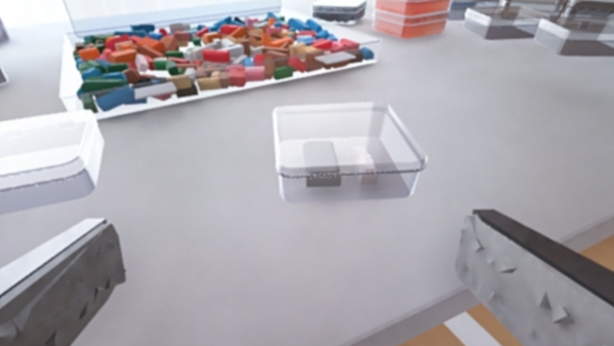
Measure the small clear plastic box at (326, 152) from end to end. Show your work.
True size ≈ 5.6 cm
Endpoints: (274, 155), (422, 148)
Apparent size = √((422 − 274)² + (155 − 148)²) = 148 px
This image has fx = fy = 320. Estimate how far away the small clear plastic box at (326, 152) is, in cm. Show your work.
Distance = focal length × true size / apparent size = 320 × 5.6 / 148 = 12.1 cm
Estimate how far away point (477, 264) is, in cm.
6.5
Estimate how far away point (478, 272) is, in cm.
6.4
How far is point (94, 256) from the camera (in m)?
0.06
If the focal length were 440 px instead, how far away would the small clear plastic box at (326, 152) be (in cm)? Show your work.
Distance = focal length × true size / apparent size = 440 × 5.6 / 148 = 16.6 cm
